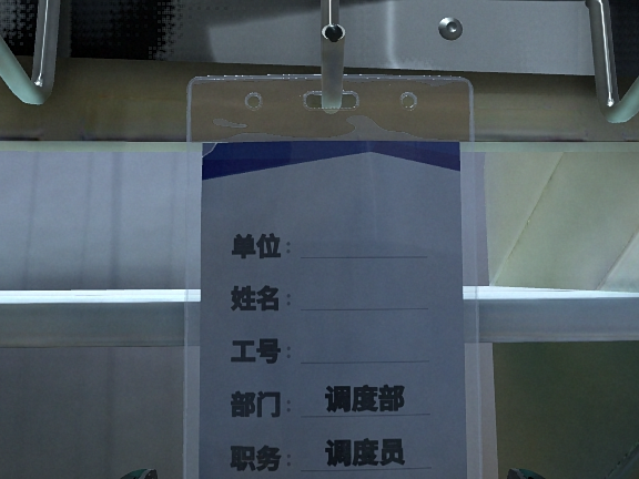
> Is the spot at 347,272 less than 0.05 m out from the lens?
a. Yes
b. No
b
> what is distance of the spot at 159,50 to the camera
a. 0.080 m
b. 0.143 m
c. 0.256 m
b
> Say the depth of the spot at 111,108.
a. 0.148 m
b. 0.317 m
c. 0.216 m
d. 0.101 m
a
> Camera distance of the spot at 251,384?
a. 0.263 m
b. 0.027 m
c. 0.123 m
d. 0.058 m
c
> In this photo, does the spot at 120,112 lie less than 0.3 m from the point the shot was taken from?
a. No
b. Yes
b
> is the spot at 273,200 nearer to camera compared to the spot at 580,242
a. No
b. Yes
b
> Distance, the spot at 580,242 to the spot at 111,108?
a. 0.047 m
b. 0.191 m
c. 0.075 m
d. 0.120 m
b
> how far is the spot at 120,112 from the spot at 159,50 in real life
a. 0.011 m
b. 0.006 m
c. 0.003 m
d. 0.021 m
d
